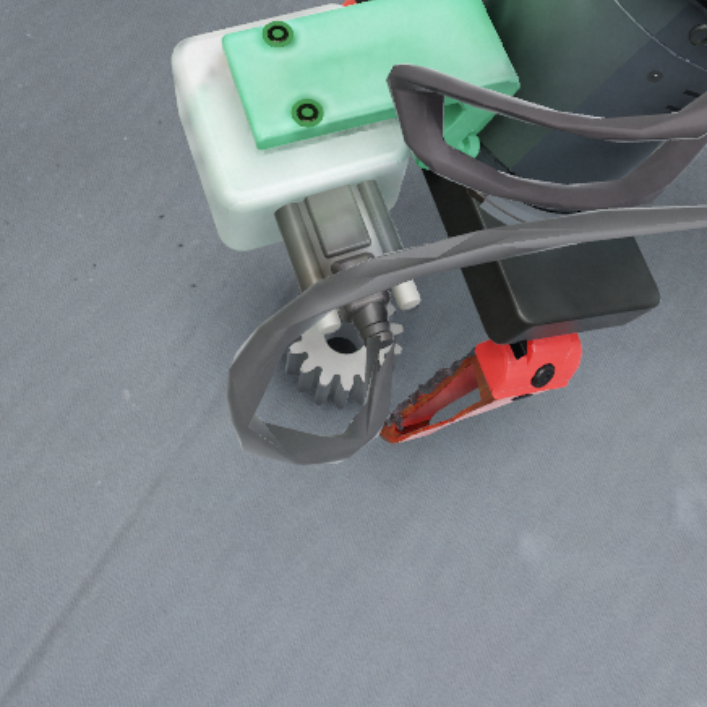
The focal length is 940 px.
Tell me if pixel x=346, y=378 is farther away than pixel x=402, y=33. yep
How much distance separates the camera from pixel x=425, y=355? 364 millimeters
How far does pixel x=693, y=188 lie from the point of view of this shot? 402 millimeters
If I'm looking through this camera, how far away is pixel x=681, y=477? 360 millimeters
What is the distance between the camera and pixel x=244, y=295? 364 millimeters
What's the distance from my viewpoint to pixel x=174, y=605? 324 millimeters
